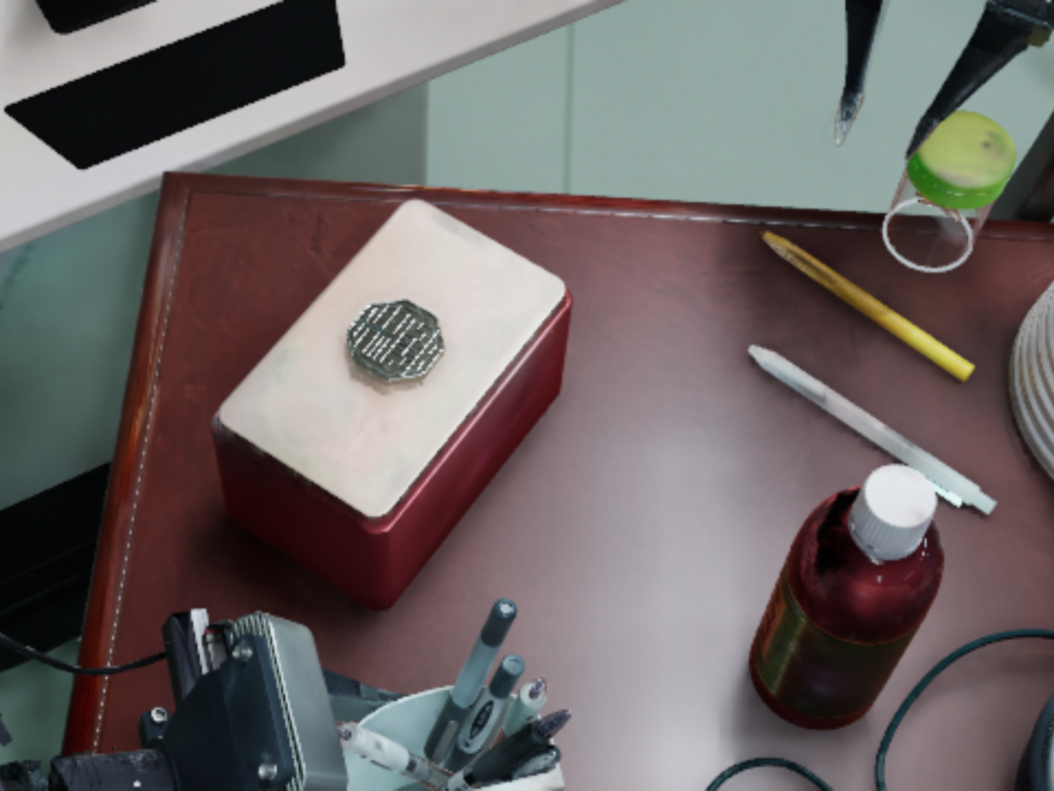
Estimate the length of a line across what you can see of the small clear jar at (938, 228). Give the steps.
Real size ≈ 4.6 cm
Edge pixels: (889, 210), (974, 242)
Apparent size = sqrt((974 - 889)^2 + (242 - 210)^2) = 91 px
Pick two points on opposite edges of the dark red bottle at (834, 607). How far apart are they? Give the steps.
Real size ≈ 5.9 cm
Edge pixels: (777, 579), (908, 644)
Apparent size = sqrt((908 - 777)^2 + (644 - 579)^2) = 146 px
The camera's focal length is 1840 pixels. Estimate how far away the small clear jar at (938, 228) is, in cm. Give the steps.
Depth = focal length * real size / apparent size = 1840 * 4.6 / 91 = 93.0 cm
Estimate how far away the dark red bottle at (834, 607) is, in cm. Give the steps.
Depth = focal length * real size / apparent size = 1840 * 5.9 / 146 = 74.4 cm
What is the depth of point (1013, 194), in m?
0.997
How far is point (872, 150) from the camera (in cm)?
189.5
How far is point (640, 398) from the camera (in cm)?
91.1
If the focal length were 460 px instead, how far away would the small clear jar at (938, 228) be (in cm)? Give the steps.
Depth = focal length * real size / apparent size = 460 * 4.6 / 91 = 23.3 cm
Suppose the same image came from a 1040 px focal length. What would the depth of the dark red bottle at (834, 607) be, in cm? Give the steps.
Depth = focal length * real size / apparent size = 1040 * 5.9 / 146 = 42.0 cm
